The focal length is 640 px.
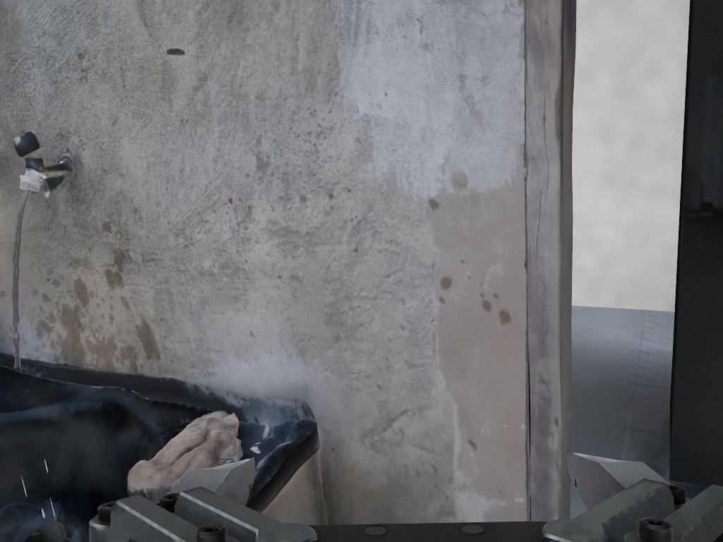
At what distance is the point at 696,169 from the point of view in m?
1.576

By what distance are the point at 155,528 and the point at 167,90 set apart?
2.290 ft

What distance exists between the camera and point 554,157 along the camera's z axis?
1.897 ft

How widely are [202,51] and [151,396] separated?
0.474 meters

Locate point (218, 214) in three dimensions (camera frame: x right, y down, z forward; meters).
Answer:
(-0.171, -0.067, 0.765)

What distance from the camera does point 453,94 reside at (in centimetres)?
60.3

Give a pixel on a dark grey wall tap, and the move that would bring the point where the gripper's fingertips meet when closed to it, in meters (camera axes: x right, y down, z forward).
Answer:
(35,168), offset (-0.421, -0.193, 0.566)

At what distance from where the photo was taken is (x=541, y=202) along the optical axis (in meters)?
0.593

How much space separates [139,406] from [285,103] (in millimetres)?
477

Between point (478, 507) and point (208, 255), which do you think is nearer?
point (478, 507)

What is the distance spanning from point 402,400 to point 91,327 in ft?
1.571

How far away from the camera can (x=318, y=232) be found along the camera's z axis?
0.711 m

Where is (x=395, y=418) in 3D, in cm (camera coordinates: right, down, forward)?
(3.9, 17.0, 73.2)

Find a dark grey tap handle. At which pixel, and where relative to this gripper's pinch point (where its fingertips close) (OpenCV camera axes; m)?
(28, 141), offset (-0.423, -0.223, 0.554)

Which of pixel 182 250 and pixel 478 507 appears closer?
pixel 478 507

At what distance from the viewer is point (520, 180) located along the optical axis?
1.953 ft

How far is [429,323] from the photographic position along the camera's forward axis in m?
0.678

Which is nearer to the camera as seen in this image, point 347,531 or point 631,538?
point 631,538

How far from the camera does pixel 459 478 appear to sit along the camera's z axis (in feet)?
2.336
